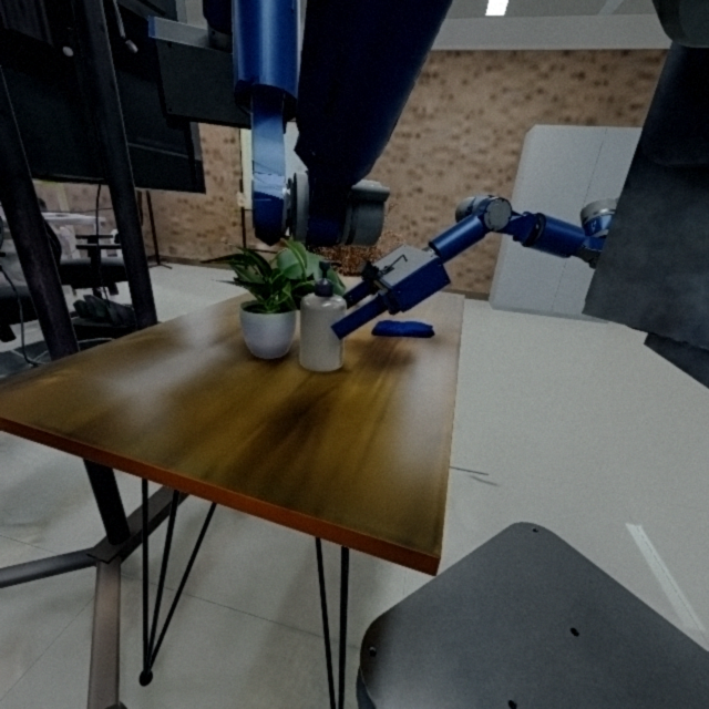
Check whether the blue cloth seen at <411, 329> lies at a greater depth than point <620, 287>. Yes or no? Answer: yes
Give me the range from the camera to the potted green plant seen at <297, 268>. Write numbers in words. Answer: five hundred sixty-one millimetres
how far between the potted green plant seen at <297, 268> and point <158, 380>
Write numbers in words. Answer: two hundred sixty-eight millimetres
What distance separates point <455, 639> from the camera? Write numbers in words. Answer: five hundred sixty-nine millimetres
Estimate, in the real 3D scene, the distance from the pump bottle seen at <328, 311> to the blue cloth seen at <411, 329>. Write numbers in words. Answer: two hundred seventy-one millimetres
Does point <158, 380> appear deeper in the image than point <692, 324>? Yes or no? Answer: yes
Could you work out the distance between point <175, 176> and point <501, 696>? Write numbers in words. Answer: one thousand three hundred sixty-two millimetres
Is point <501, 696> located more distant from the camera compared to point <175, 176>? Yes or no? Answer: no
